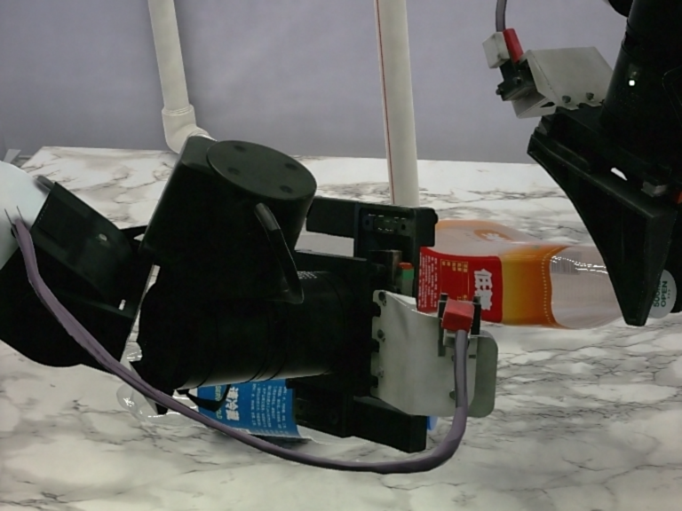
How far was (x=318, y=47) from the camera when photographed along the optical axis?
1527 millimetres

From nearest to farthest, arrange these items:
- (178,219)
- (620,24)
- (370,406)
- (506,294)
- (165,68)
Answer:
(178,219) < (370,406) < (506,294) < (620,24) < (165,68)

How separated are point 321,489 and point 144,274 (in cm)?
33.6

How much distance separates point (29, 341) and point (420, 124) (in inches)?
33.07

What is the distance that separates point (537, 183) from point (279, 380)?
487 millimetres

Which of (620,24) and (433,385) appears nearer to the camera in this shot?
(433,385)

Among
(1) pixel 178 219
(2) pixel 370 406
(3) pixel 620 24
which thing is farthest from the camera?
(3) pixel 620 24

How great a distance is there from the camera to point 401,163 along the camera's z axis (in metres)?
1.260

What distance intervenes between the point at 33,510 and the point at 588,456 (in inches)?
15.04

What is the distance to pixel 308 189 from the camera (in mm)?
742

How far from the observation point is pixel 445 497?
1.018 m

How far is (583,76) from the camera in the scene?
92.1 cm

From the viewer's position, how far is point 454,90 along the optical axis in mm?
1514

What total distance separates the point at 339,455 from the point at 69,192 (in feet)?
1.173

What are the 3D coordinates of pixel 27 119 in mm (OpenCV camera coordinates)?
(-339, -147, 1644)

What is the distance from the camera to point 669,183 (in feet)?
2.750

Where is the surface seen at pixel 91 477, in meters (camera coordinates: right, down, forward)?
(-0.175, 0.156, 1.068)

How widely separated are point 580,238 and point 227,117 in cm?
42.6

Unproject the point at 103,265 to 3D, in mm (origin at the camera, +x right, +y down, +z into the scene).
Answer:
(-119, 5, 764)

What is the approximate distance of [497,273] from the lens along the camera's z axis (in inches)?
36.09

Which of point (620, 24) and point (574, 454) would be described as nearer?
point (574, 454)

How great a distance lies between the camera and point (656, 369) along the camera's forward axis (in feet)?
3.751
